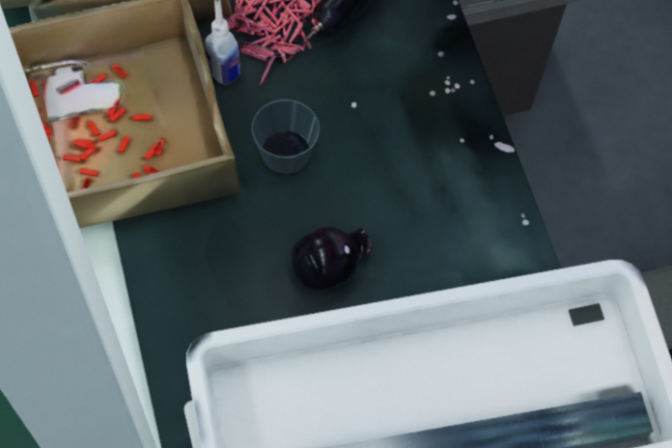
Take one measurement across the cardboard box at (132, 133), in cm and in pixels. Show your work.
Actual size ~ 20.9 cm
Endpoints: (97, 7), (154, 211)
Size in pixels = sqrt((154 - 97)**2 + (211 - 7)**2) = 212 px
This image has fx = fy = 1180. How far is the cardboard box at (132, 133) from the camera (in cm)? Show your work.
Distance from the camera = focal length * actual size / size in pixels = 1180 * 20.9 / 212 = 116.3 cm
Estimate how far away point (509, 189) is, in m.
1.17
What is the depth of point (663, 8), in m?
2.20
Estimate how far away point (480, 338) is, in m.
1.00
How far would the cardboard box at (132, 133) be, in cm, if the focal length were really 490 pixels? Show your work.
Distance from the camera = focal length * actual size / size in pixels = 490 * 20.9 / 212 = 48.3 cm
